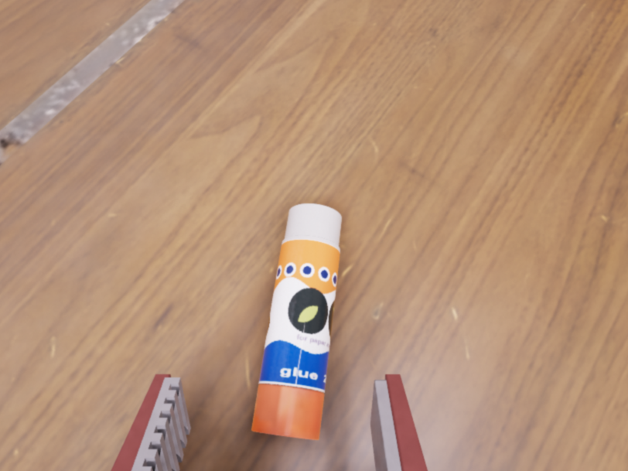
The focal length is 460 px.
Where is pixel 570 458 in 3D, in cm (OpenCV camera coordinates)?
(10.5, 9.1, 19.1)

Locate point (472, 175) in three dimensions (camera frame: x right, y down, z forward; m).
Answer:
(0.083, -0.031, 0.241)

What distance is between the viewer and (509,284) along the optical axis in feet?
0.718

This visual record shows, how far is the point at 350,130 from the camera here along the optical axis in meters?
0.252

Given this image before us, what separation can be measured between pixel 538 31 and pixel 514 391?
0.213 meters

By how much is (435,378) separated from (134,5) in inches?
10.98

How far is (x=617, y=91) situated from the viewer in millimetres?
262

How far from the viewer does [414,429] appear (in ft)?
0.350

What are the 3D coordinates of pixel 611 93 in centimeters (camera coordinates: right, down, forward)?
(16.9, -8.1, 26.1)

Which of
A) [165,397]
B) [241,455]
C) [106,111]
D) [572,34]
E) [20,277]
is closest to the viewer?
[165,397]

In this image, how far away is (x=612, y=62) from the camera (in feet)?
0.885

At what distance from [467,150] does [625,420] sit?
142mm

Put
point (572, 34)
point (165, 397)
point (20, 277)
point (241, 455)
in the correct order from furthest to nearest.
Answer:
1. point (572, 34)
2. point (20, 277)
3. point (241, 455)
4. point (165, 397)

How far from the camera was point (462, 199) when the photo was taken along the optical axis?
236 millimetres

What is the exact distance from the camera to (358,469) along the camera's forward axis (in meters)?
0.190

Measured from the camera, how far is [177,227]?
0.757 feet

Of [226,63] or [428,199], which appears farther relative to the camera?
[226,63]

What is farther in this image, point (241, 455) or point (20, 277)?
point (20, 277)

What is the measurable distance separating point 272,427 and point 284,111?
164 mm

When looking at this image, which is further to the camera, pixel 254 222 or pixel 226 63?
pixel 226 63

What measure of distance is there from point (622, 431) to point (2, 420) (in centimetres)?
26.1

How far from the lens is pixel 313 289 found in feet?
0.626

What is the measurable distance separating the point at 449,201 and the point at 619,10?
18.0 cm
